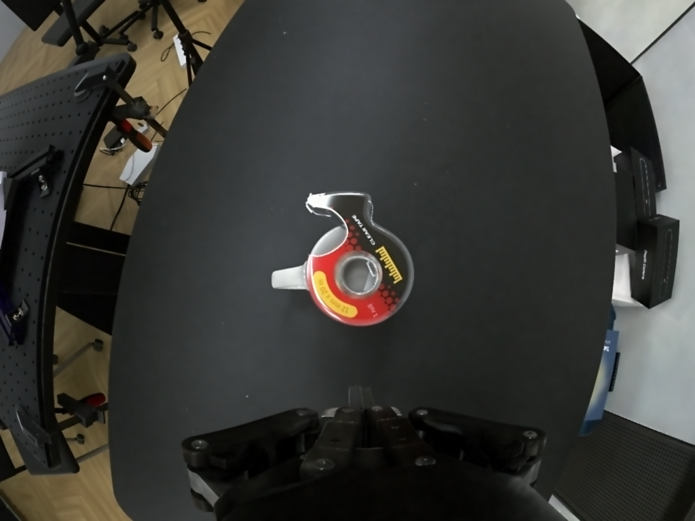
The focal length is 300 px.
In this image, the depth of pixel (158, 201) is roughly 34.6 cm.
Measured from the camera, the black tripod stand seen at (190, 50) is 73.4 cm away.
From the look of it, the clear tape dispenser seen at (373, 310) is 18.5 cm from the camera.
The camera sees pixel (602, 406) at a depth of 51.3 cm.
The depth of pixel (133, 158) is 111.1 cm.
The depth of pixel (222, 238) is 33.9 cm.
